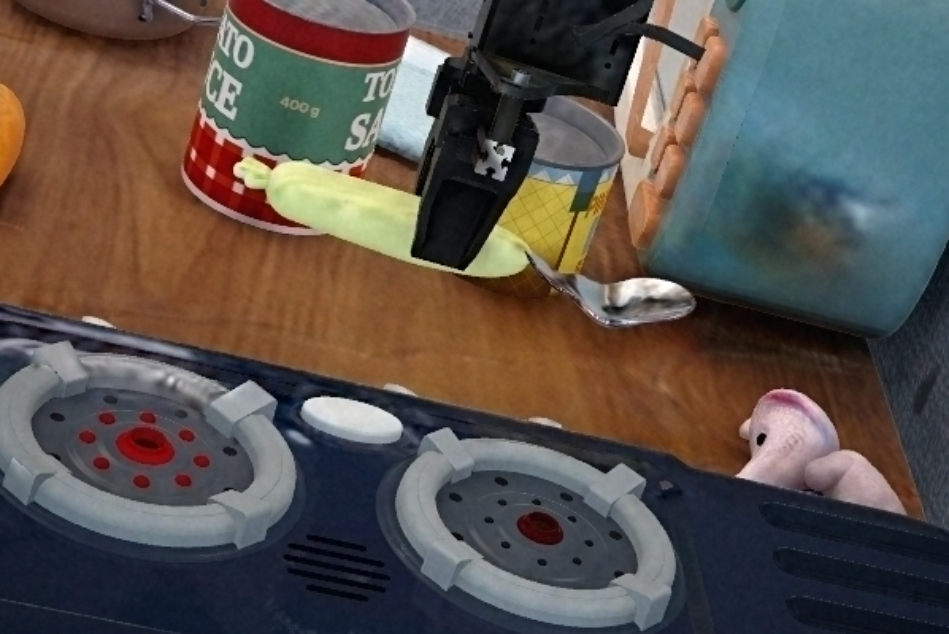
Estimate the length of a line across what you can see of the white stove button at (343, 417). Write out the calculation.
Real size ≈ 3.0 cm
Edges: (301, 407), (401, 432)
Size in pixels = sqrt((401 - 301)^2 + (432 - 407)^2) = 103 px
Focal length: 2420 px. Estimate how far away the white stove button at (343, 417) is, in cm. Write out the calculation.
Depth = focal length * real size / size in pixels = 2420 * 3.0 / 103 = 70.5 cm
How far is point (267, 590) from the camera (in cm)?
61.9
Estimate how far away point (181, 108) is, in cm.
93.7
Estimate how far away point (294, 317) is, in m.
0.826
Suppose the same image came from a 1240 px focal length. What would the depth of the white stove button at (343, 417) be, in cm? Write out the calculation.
Depth = focal length * real size / size in pixels = 1240 * 3.0 / 103 = 36.1 cm
